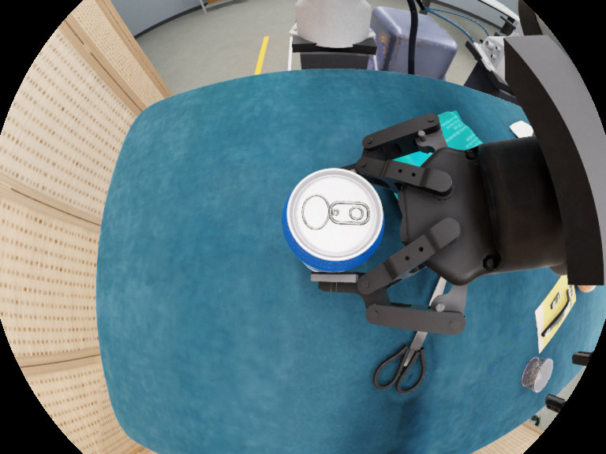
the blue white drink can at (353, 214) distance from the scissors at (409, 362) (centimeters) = 20.7
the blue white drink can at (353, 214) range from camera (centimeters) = 12.1
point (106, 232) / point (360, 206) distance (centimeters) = 41.1
